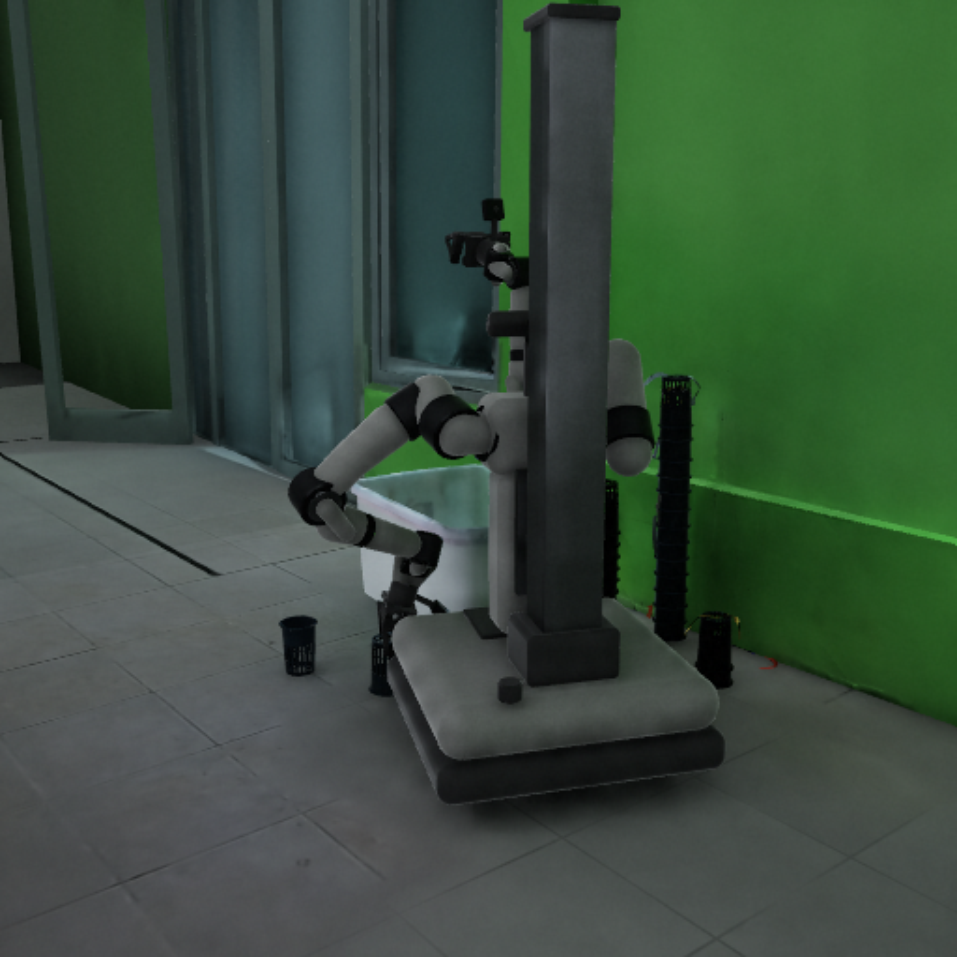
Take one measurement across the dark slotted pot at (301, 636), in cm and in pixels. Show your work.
Physical size ≈ 13.0 cm
Opposite edges: (298, 615), (298, 676)
Size in the image = 676 − 615 = 61 px
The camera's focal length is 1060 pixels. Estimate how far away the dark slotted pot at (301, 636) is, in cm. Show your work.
Distance from the camera = focal length × physical size / size in the image = 1060 × 13.0 / 61 = 225.9 cm
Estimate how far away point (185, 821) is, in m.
1.698
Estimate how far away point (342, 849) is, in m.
1.620
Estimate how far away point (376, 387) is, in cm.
344.9
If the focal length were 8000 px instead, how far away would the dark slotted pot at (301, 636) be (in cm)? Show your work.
Distance from the camera = focal length × physical size / size in the image = 8000 × 13.0 / 61 = 1704.9 cm
